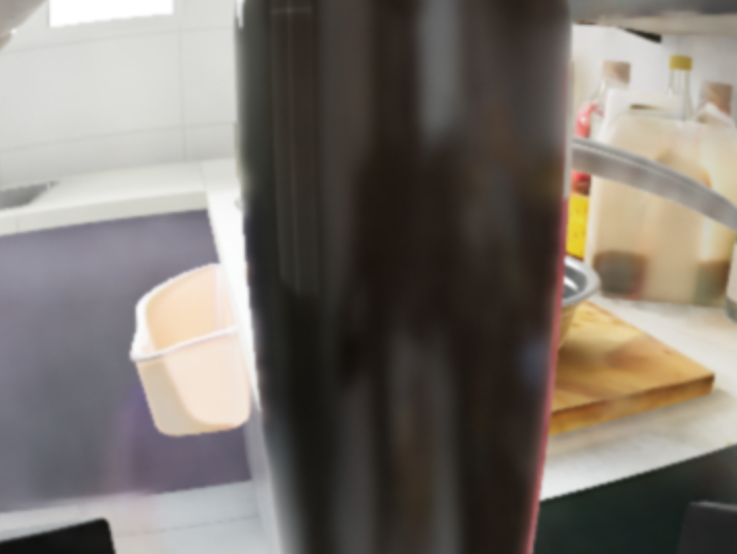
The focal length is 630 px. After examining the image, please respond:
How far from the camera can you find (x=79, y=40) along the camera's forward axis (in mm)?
1690

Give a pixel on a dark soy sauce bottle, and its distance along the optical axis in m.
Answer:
(455,21), 0.086 m

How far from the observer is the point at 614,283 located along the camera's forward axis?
633mm

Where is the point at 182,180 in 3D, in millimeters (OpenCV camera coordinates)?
(-460, -245, 1515)

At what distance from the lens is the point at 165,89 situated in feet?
5.952

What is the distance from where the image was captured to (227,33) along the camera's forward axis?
1818 mm

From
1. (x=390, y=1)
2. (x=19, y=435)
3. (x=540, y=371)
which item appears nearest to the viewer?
(x=390, y=1)

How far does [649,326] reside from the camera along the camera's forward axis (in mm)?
569

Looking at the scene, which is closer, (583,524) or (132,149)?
(583,524)

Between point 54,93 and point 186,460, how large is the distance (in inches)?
45.50

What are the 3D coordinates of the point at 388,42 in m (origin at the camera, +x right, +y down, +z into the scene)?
(0.003, -0.034, 0.086)

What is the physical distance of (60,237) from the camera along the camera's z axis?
1.293 meters

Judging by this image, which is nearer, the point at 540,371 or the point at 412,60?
the point at 412,60

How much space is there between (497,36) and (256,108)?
0.040 metres

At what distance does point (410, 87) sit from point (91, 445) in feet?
5.218

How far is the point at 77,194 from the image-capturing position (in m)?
1.415

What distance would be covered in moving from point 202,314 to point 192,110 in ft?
3.614

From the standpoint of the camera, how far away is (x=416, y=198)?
9.3 cm
